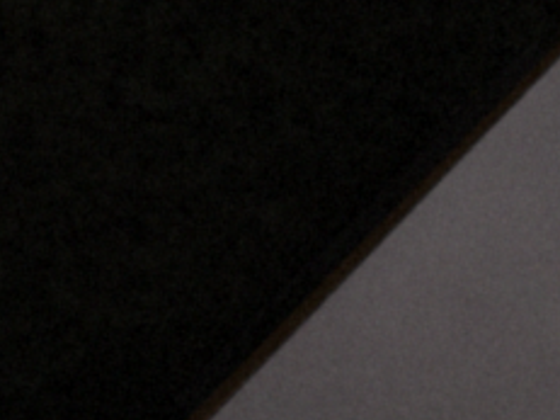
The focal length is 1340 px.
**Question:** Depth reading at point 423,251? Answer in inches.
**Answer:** 8.5 inches

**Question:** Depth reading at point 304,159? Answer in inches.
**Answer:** 35.3 inches

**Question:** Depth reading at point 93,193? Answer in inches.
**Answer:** 34.8 inches

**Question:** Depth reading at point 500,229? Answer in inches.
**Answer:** 8.5 inches

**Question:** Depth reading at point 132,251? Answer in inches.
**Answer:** 34.9 inches

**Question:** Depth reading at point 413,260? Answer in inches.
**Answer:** 8.5 inches

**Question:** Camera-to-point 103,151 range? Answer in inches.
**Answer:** 34.8 inches

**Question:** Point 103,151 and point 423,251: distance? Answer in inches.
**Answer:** 26.9 inches

